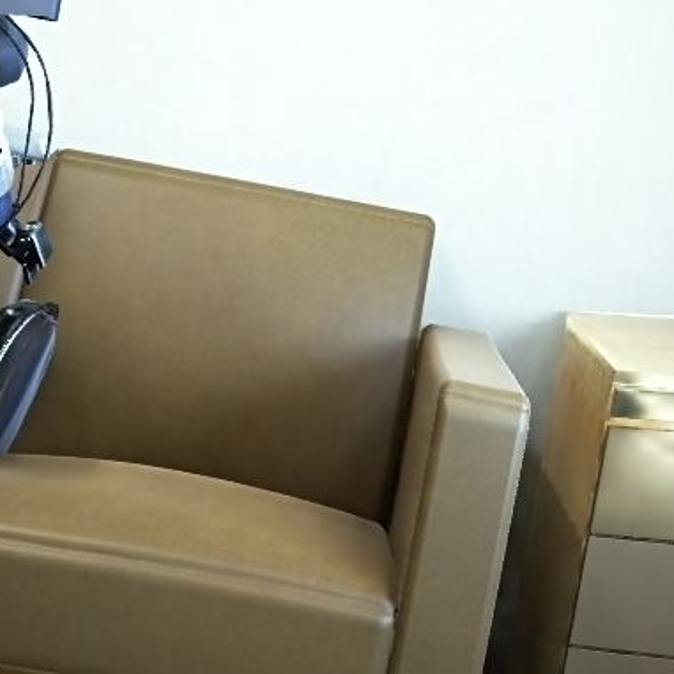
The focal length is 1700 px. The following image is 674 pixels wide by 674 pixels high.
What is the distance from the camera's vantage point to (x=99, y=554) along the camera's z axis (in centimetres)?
193.2

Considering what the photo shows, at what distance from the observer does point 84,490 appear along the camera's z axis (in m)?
2.04

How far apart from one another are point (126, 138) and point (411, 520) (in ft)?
2.96

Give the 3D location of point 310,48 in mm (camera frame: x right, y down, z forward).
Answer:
(-41, -440, 2588)

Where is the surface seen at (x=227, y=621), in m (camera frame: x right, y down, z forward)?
(-0.123, 0.320, 1.924)

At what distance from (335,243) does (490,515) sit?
0.67m

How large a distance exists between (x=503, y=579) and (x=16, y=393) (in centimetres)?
87.7

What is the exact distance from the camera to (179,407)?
2410 millimetres

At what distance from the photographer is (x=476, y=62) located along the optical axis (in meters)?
2.58

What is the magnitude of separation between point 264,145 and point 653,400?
83.1 cm

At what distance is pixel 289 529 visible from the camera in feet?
6.71

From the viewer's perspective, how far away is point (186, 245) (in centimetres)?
244.0

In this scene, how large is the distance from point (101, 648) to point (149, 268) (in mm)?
669

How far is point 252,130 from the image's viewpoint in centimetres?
260.5

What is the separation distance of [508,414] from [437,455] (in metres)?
0.09

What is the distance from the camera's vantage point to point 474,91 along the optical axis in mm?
2589

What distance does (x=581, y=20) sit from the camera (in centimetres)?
257.2

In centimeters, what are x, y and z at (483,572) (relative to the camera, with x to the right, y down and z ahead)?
(16.5, 26.3, 190.9)
